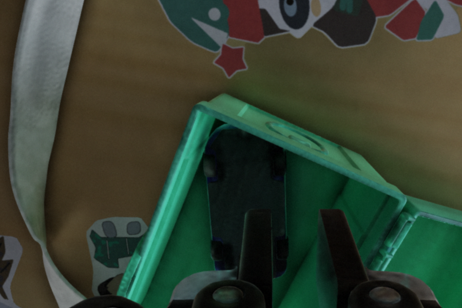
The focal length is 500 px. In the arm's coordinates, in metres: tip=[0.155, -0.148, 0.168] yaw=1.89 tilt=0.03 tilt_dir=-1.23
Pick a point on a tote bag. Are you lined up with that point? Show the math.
Tote bag: pixel (32, 99)
Spot straight below the gripper: (292, 144)
Gap right in the image ≈ -0.106 m
Gap up in the image ≈ 0.021 m
Image right, in the arm's axes = (cos(yaw), sin(yaw)) = (cos(1.89), sin(1.89)) = (-0.314, 0.949)
Image up, in the arm's axes = (-sin(yaw), cos(yaw)) = (-0.949, -0.314)
Move = gap right × image right + gap up × image up = -0.106 × (-0.314, 0.949) + 0.021 × (-0.949, -0.314) = (0.013, -0.107) m
New position = tip + move = (0.155, -0.148) + (0.013, -0.107) = (0.168, -0.255) m
Length of the move = √(0.013² + (-0.107)²) = 0.108 m
Lined up (within 0.02 m)? 0.108 ≥ 0.02, so no
